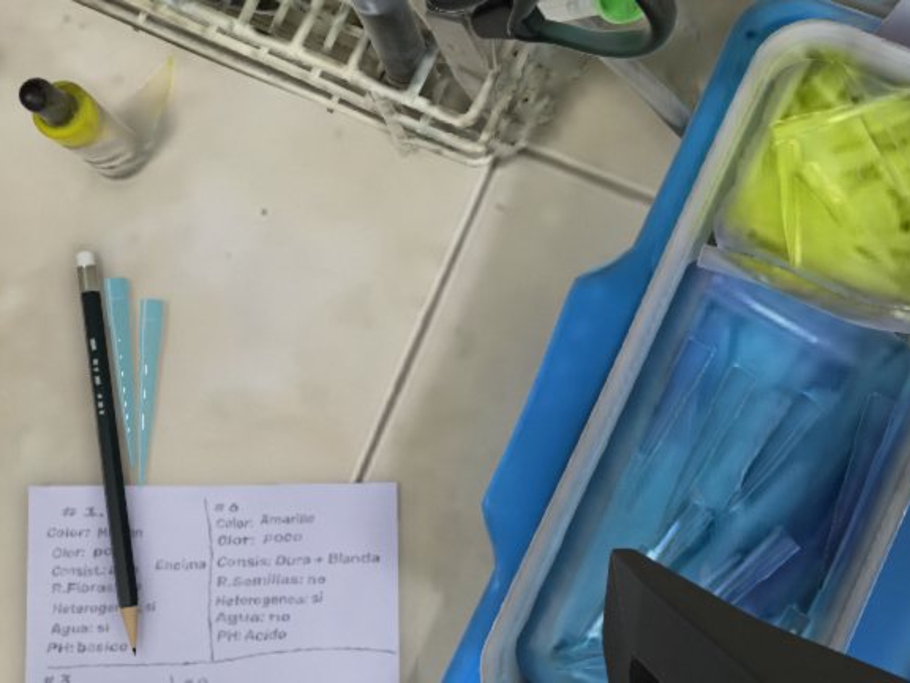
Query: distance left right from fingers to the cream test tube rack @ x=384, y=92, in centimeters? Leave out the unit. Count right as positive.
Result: 2.8
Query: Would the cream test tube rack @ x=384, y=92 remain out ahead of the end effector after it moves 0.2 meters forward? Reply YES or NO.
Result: YES
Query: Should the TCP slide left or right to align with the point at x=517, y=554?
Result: right
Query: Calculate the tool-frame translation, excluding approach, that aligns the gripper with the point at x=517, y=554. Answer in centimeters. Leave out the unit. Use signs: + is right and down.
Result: [7.3, 15.3]
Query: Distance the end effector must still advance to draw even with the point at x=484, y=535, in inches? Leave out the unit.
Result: 10.4
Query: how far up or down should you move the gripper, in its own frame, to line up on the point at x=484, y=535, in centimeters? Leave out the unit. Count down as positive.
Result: 16.5
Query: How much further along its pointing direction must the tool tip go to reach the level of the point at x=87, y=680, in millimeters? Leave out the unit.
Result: 254
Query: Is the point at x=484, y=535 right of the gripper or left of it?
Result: right
